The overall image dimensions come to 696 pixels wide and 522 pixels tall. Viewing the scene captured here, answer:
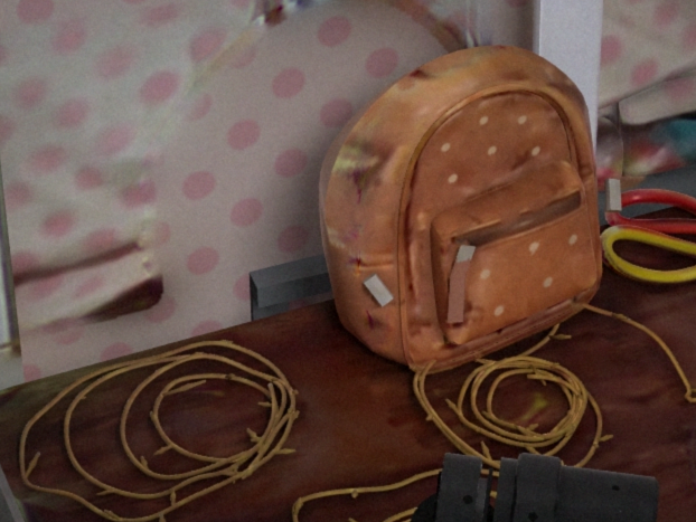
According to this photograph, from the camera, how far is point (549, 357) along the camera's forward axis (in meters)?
1.989

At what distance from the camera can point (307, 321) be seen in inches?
79.68

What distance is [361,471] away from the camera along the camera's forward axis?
1897mm

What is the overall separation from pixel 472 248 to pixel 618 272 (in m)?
0.183

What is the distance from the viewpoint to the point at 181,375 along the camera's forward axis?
1.978m

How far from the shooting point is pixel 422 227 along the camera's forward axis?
1924mm

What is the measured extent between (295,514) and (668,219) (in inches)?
16.55

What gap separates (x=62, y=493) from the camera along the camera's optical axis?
73.69 inches

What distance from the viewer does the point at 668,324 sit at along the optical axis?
2.016m

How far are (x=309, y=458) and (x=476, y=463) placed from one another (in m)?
0.615

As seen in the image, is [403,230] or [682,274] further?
[682,274]

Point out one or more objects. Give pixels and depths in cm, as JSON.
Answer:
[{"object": "large yellow wire coil", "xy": [294, 511], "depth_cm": 185.4}, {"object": "orange backpack", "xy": [445, 155], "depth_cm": 191.3}]

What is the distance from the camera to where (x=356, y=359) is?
1.990 metres

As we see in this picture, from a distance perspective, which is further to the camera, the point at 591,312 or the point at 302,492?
the point at 591,312

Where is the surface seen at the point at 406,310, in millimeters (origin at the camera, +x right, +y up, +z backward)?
(42, -35, -1944)

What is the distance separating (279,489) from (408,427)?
109mm

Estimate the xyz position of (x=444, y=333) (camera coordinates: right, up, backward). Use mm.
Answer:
(69, -52, -1947)
